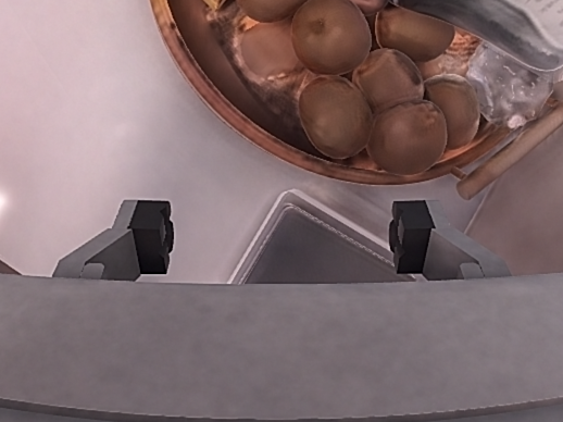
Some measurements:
[request] How far left or right, up or down, and forward or back must the fingertips move to reach the brown oval food at (338,36) in m? Return JSON. Positive means right and up and forward.
[reply] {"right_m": 0.030, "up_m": 0.017, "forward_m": 0.132}
[request] Tell me whether the hand should shift up or down, as the wrist camera sees it, to point at the spot at (393,278). Return JSON.
[reply] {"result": "down"}
[request] Sideways distance, fingertips to the spot at (438,78) in m? Return JSON. Use signs: + is right.
[reply] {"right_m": 0.095}
[request] Is the spot at (426,49) less than 0.3 m from the gripper's fingertips? Return JSON.
[reply] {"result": true}
[request] hmm, the spot at (393,278)... left of my hand or right? Return JSON.
[reply] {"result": "right"}
